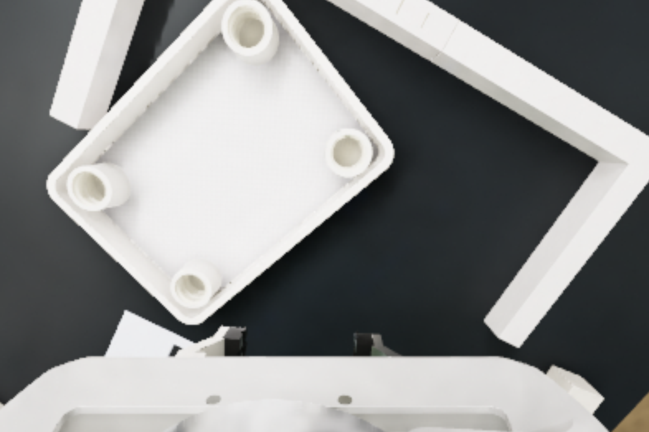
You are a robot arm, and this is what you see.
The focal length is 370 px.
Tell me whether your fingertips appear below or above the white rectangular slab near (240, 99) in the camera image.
below
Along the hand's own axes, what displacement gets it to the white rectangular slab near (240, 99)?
left 1.8 in, up 6.0 in, forward 3.3 in
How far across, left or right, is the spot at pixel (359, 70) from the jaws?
right 1.6 in
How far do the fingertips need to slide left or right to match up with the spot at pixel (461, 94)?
right 4.6 in
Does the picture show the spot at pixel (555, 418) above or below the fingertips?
below
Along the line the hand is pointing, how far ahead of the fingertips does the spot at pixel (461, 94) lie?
approximately 3.4 in
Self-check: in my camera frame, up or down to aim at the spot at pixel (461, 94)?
up
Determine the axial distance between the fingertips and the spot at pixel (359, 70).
approximately 3.4 in
